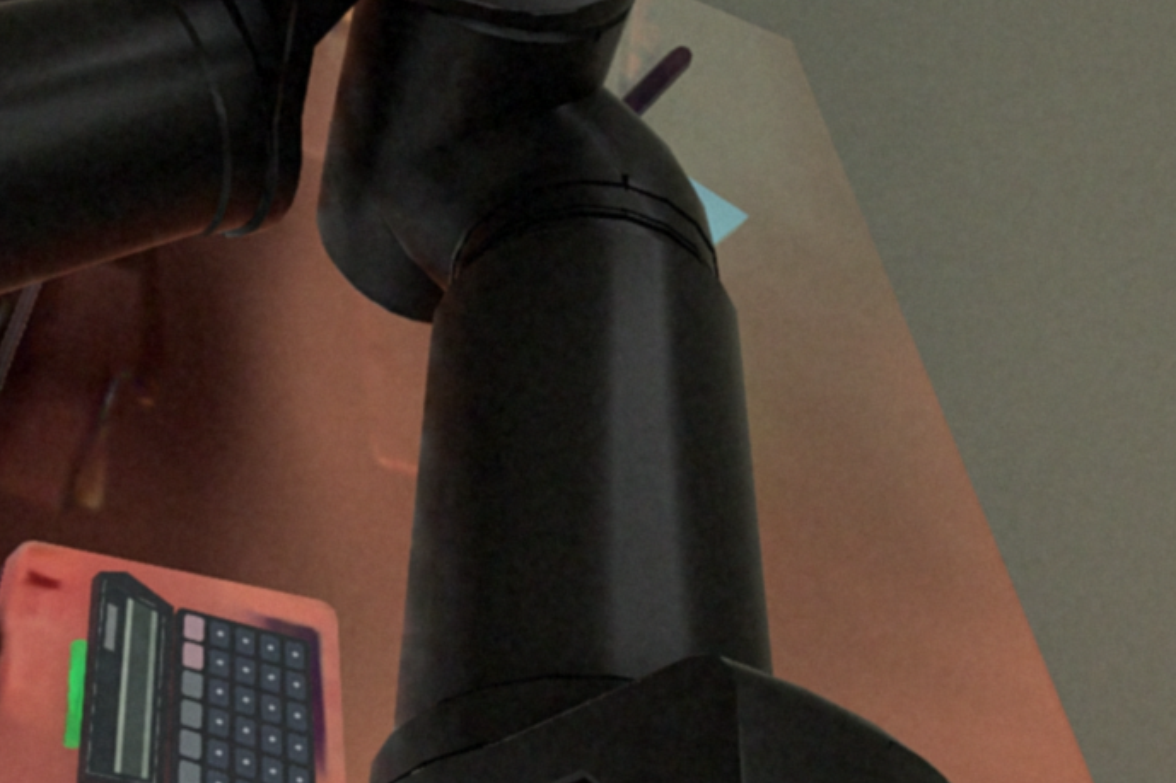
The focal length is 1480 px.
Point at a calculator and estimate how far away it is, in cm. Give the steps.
Pixel: (144, 729)
Edges: (84, 673), (313, 740)
Apparent span = √((313 − 84)² + (740 − 673)²) = 239 px
True span ≈ 21.2 cm
Depth = focal length × true span ÷ apparent span = 1480 × 21.2 ÷ 239 = 131.3 cm
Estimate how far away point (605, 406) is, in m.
0.334
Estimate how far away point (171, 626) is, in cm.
129.9
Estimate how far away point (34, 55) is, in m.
0.378
